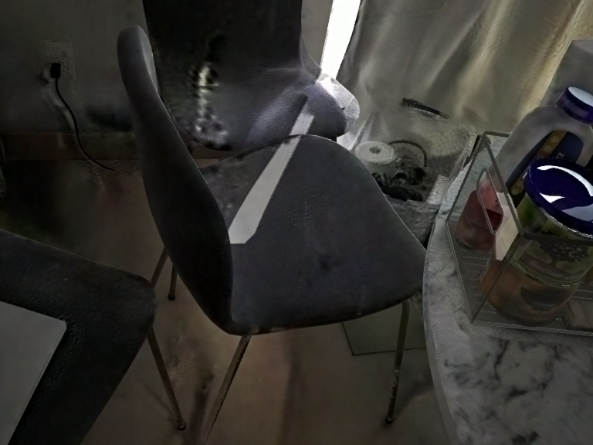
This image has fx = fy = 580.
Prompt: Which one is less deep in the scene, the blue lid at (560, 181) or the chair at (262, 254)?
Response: The blue lid.

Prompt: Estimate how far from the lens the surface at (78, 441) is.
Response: 706 mm.

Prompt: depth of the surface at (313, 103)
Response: 1329 mm.

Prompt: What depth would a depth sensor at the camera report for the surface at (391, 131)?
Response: 1900 mm.

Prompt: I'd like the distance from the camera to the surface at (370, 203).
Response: 1132 mm.

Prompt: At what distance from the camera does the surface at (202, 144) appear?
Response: 1188 mm.

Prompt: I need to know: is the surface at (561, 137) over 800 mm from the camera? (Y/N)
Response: N.

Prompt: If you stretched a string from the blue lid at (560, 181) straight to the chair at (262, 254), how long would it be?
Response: 582 mm.

